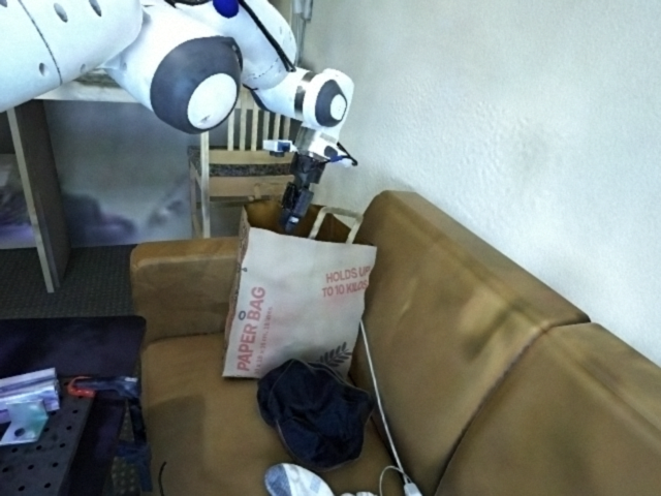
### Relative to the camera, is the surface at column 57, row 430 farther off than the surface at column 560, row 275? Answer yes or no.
No.

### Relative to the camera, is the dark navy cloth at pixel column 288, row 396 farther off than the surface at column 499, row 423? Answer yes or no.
Yes.

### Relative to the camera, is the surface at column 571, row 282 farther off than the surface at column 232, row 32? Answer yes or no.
Yes.

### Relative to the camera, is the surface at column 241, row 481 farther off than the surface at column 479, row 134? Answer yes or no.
No.

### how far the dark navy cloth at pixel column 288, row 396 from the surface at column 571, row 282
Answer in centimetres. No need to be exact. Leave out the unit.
58

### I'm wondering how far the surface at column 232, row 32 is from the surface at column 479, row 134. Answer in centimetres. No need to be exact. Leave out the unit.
63

